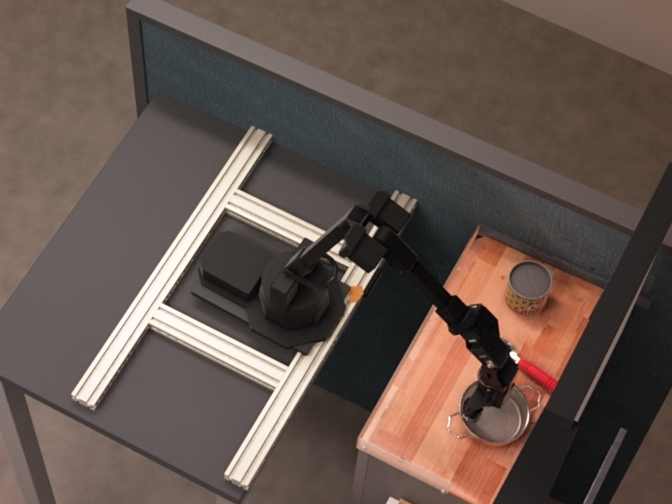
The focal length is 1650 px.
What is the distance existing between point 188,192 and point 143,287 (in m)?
0.200

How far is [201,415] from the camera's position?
2514mm

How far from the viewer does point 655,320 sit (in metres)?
2.653

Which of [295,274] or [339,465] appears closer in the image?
[295,274]

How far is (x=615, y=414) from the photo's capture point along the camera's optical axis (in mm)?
2972

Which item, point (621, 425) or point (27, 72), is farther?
point (27, 72)

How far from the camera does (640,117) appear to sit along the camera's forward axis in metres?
3.888

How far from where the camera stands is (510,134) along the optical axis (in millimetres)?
3848

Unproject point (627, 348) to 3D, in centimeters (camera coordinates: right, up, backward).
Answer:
(48.7, -16.1, -276.5)

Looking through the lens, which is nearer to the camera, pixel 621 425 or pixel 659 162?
pixel 621 425

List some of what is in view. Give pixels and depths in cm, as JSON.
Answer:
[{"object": "can", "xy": [527, 275], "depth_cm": 258.7}]

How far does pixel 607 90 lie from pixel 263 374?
1679mm

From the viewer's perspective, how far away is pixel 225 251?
258.7 cm

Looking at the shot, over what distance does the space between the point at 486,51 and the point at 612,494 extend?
3.963 ft

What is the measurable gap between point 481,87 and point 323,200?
1.291m

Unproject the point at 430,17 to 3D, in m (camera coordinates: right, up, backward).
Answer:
(0.229, 0.568, -4.003)

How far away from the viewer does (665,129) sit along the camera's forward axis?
3874 millimetres

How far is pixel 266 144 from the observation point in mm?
2736
